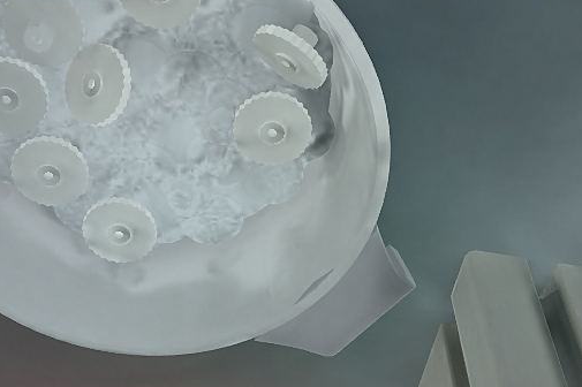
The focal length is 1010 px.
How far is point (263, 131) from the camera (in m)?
0.202
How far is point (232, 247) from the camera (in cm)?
22.6
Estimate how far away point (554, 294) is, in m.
0.267
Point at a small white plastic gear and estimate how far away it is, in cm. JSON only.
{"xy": [267, 124], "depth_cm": 20.1}
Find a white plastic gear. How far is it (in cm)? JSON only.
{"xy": [40, 177], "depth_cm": 20.8}
